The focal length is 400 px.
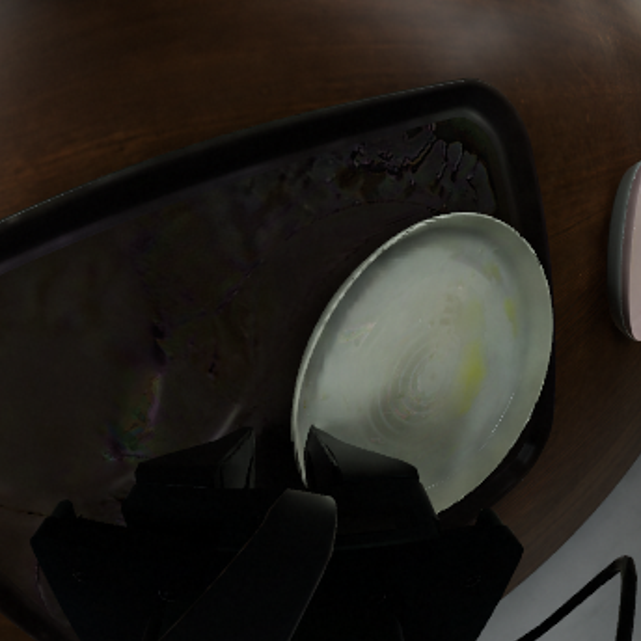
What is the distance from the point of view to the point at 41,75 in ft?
0.360

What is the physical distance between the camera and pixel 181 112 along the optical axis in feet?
0.458

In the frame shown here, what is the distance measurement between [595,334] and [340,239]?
0.296 metres

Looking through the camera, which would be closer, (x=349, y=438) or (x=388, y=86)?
(x=388, y=86)

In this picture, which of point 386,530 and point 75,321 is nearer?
point 386,530

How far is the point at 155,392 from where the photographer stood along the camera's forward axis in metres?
0.163

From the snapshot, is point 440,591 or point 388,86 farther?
point 388,86

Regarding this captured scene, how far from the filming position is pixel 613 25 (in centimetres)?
26.6

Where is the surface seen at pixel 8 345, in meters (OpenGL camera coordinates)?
(-0.129, -0.016, -0.130)

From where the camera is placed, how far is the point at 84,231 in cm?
13.3

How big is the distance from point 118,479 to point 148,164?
0.475 feet

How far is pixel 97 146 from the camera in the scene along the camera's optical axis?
0.424 ft

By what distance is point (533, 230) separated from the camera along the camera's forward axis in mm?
225

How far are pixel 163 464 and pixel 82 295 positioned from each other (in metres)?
0.089

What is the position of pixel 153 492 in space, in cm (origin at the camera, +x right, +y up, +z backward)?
(-3.6, -4.1, -8.0)

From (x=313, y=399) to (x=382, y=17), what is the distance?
200mm

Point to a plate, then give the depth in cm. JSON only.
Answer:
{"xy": [615, 256], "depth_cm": 28.0}

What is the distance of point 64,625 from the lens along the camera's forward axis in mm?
173
